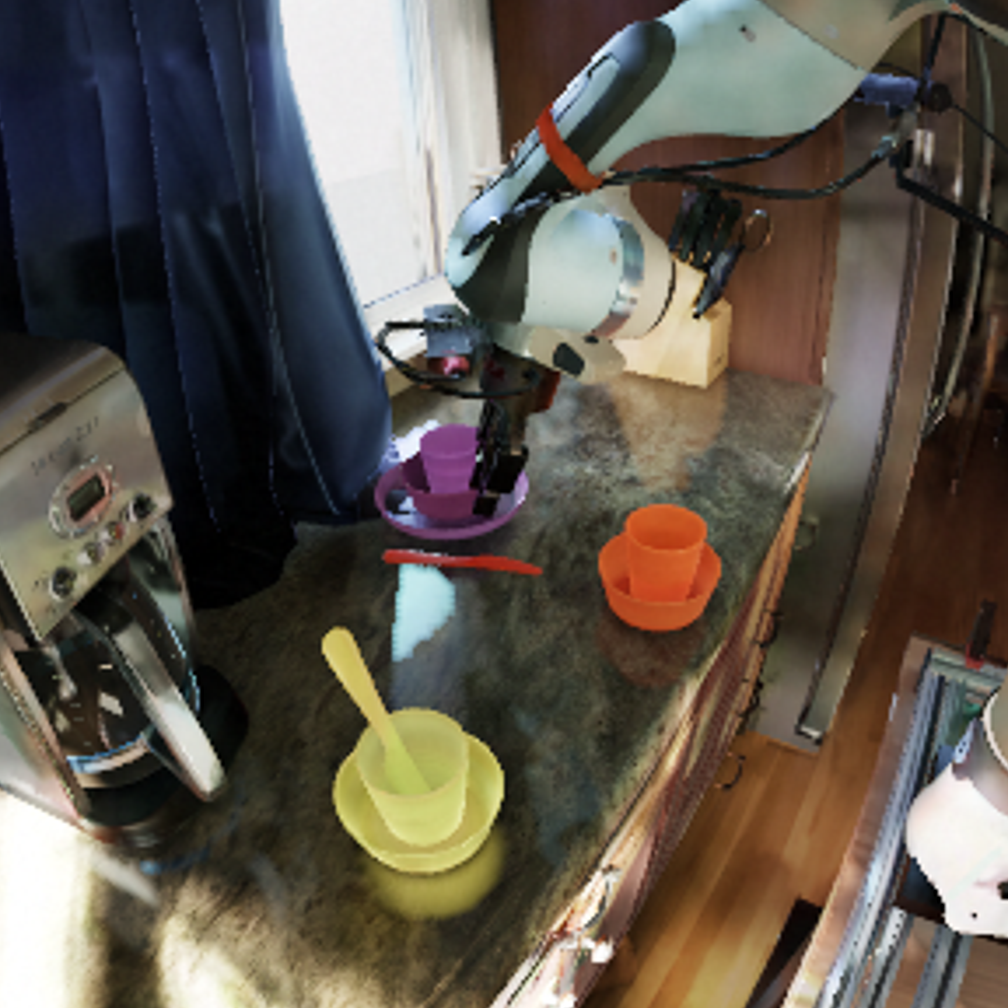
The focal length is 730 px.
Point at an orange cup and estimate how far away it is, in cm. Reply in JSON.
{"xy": [677, 530], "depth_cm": 69.0}
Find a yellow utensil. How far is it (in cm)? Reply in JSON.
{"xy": [397, 768], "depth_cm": 48.4}
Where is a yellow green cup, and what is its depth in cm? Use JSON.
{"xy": [411, 820], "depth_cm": 45.2}
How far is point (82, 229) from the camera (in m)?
0.608
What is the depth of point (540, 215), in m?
0.452
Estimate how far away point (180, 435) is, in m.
0.741
